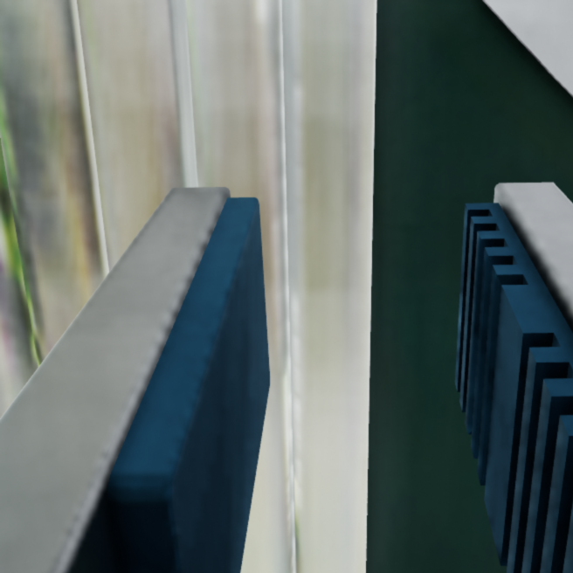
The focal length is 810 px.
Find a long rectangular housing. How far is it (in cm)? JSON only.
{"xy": [334, 175], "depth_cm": 10.5}
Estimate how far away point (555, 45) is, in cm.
13.6
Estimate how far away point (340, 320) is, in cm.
11.3
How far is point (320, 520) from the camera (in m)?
0.127
